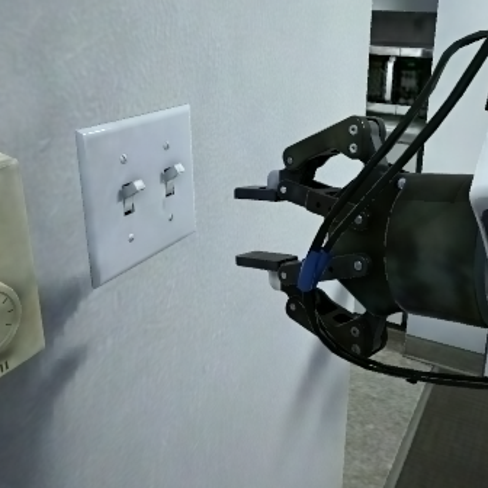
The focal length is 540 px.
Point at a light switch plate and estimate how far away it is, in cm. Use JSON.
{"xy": [118, 164], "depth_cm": 37.6}
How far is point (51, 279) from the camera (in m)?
0.345
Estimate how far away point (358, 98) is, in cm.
81.1
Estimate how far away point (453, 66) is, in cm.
182.2
